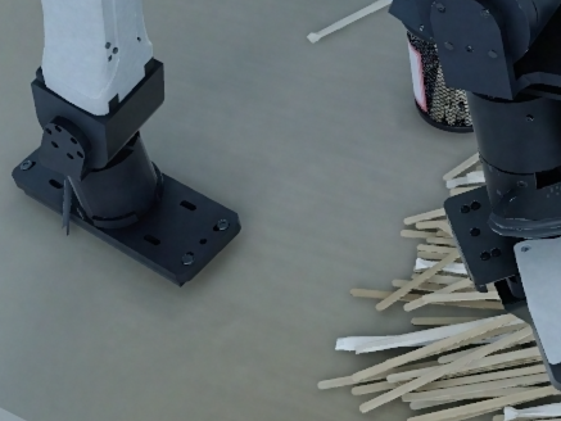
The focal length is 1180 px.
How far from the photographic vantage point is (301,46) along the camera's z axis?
1034mm

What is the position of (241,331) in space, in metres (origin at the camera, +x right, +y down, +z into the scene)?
(-0.027, 0.086, 0.837)

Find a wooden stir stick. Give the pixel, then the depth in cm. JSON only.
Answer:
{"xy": [511, 318], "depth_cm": 78.9}

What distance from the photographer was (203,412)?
0.797 meters

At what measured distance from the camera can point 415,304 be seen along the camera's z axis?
0.810 meters

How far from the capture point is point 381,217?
885 mm

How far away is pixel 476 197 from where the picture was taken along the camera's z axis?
660 mm

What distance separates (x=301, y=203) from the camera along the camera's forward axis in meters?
0.909

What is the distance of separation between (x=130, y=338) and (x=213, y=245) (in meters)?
0.090

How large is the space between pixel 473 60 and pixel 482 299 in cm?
32.3

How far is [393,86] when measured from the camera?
97.9cm

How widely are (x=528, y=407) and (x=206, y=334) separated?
0.233 metres

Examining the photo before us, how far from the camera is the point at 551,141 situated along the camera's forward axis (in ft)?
1.862

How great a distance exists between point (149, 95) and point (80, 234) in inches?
6.32

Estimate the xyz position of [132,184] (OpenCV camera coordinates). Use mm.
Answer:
(-109, -19, 878)
